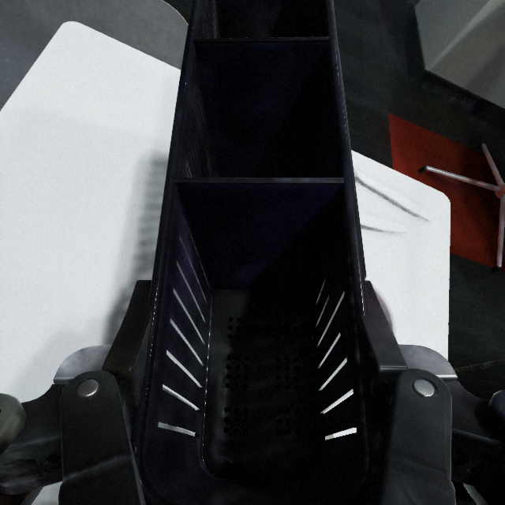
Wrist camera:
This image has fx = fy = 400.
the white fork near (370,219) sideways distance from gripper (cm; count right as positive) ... +11
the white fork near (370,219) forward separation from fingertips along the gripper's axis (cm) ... 24
